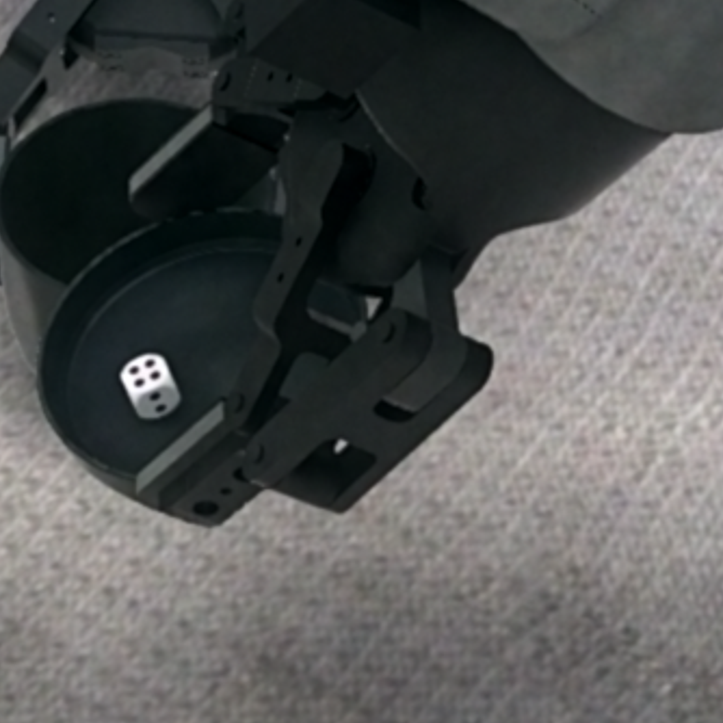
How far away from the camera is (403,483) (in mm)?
1061

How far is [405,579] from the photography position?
1040mm

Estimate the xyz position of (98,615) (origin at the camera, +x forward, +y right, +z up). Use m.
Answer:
(1.030, -0.070, -0.068)

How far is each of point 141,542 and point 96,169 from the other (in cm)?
10.7

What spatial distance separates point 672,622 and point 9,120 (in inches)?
8.91

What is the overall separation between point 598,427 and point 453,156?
267mm

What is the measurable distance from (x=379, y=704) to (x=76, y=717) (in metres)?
0.08

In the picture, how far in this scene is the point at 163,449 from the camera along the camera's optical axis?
35.02 inches

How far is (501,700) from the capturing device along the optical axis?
1.02m

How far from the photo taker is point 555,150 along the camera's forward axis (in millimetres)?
817

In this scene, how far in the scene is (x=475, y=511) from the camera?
3.458 ft

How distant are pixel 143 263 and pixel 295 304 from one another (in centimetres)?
10.7

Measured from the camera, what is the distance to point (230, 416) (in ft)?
2.85

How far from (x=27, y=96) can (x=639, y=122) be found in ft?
0.98

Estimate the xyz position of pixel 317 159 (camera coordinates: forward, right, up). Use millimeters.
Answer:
(859, -10, 45)

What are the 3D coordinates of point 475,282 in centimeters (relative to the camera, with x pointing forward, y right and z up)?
(111.4, 3.3, 2.3)

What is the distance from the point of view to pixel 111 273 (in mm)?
952

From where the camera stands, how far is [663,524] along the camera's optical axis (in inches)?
41.48
